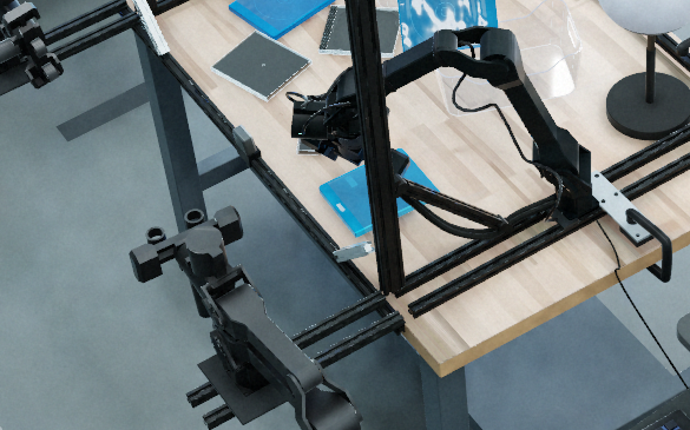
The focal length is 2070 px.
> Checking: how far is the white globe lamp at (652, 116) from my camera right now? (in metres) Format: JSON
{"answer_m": 3.6}
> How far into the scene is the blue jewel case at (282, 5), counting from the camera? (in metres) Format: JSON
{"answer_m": 3.9}
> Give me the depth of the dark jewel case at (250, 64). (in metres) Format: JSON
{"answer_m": 3.8}
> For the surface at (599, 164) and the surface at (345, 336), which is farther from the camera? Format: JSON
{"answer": "surface at (345, 336)"}
